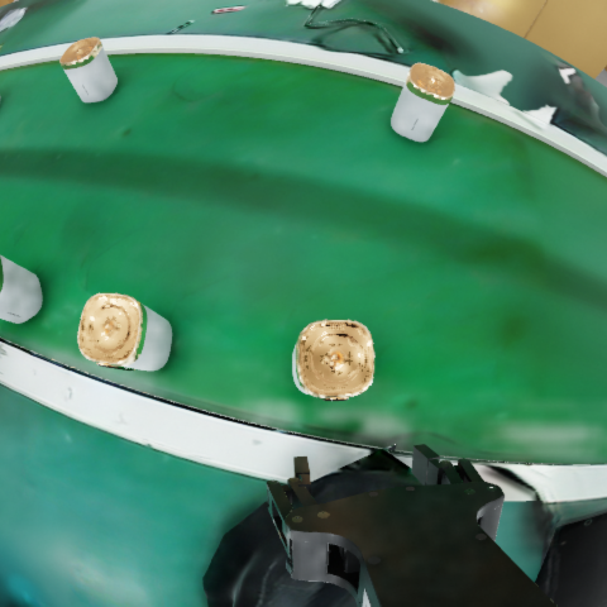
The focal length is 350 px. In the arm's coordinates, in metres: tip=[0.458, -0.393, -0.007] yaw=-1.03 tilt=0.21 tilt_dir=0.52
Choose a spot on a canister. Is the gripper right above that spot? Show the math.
Canister: pixel (331, 349)
Spot straight below the gripper: (336, 443)
Error right in the image ≈ -0.011 m
Error up in the image ≈ 0.069 m
Image right, in the arm's axes = (cos(yaw), sin(yaw)) = (cos(-1.03), sin(-1.03)) = (0.515, -0.857)
Image up, in the arm's axes = (-sin(yaw), cos(yaw)) = (0.857, 0.515)
Move = error right * image right + error up * image up = -0.011 * (0.515, -0.857) + 0.069 * (0.857, 0.515) = (0.053, 0.045) m
Target = tip + move = (0.458, -0.393) + (0.053, 0.045) = (0.511, -0.348) m
Length of the move = sqrt(0.053^2 + 0.045^2) = 0.070 m
Lined up (within 0.02 m)? 0.070 >= 0.02, so no
